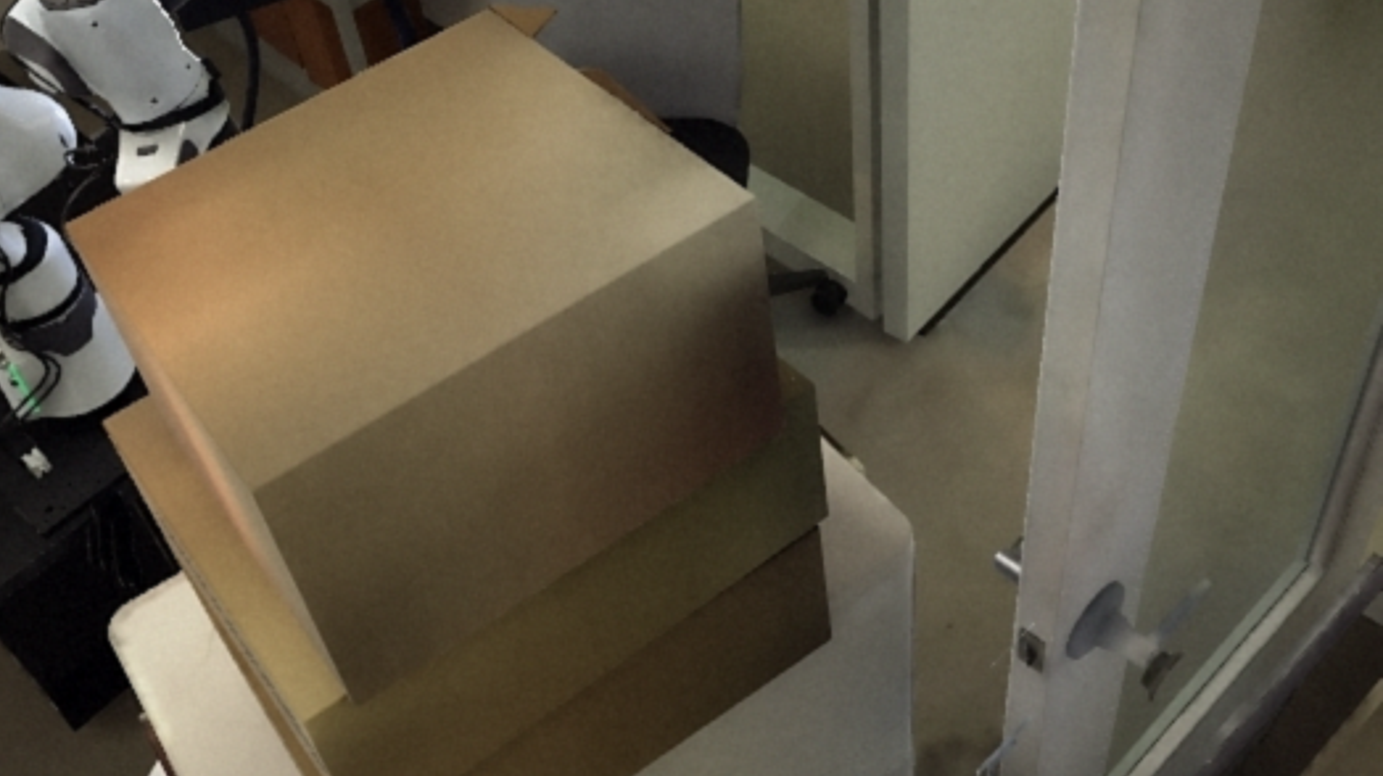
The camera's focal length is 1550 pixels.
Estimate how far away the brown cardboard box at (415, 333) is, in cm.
72.4
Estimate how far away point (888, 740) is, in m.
1.159
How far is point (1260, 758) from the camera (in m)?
2.430
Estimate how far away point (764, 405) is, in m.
0.772
